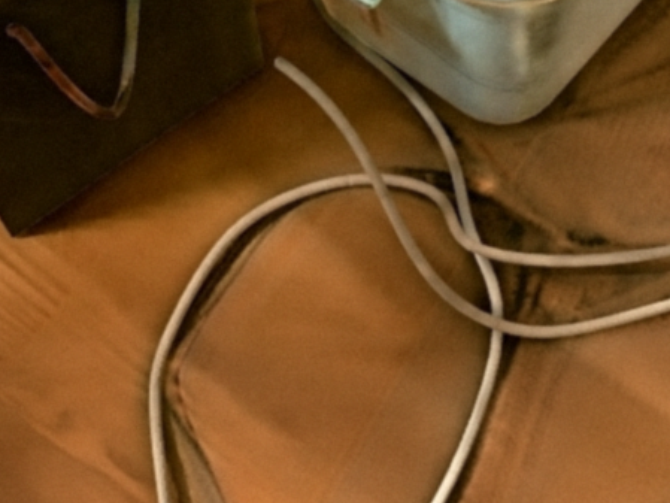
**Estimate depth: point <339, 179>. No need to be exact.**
93 centimetres

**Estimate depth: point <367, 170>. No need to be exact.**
86 centimetres

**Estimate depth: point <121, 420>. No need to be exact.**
89 centimetres

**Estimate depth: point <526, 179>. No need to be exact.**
93 centimetres

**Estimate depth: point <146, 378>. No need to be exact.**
90 centimetres

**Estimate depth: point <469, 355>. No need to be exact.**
89 centimetres

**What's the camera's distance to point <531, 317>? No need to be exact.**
90 centimetres

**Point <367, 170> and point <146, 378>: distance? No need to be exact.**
16 centimetres

